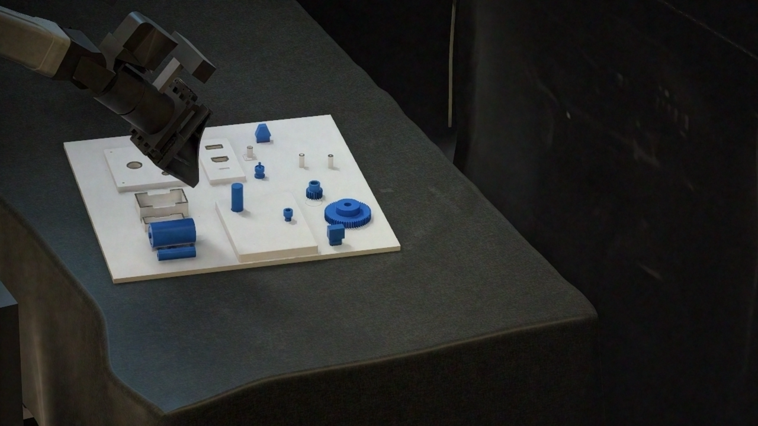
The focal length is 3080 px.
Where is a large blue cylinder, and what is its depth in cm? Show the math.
Pixel: (180, 230)
Endpoints: (148, 235), (195, 230)
Size in the image = √((195 - 148)² + (235 - 230)²) = 47 px
Physical size ≈ 6.3 cm
Distance = focal length × physical size / size in the image = 3080 × 6.3 / 47 = 412.9 cm
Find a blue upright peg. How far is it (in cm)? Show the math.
Pixel: (237, 205)
Endpoints: (237, 182), (237, 212)
Size in the image = 212 - 182 = 30 px
Physical size ≈ 4.0 cm
Distance = focal length × physical size / size in the image = 3080 × 4.0 / 30 = 410.7 cm
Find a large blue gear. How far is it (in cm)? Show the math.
Pixel: (353, 217)
Endpoints: (324, 213), (371, 213)
Size in the image = 371 - 324 = 47 px
Physical size ≈ 6.2 cm
Distance = focal length × physical size / size in the image = 3080 × 6.2 / 47 = 406.3 cm
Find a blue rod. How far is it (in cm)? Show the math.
Pixel: (163, 257)
Endpoints: (156, 255), (196, 251)
Size in the image = √((196 - 156)² + (255 - 251)²) = 40 px
Physical size ≈ 5.1 cm
Distance = focal length × physical size / size in the image = 3080 × 5.1 / 40 = 392.7 cm
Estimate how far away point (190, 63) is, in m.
3.93
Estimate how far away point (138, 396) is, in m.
3.74
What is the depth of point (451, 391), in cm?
387.3
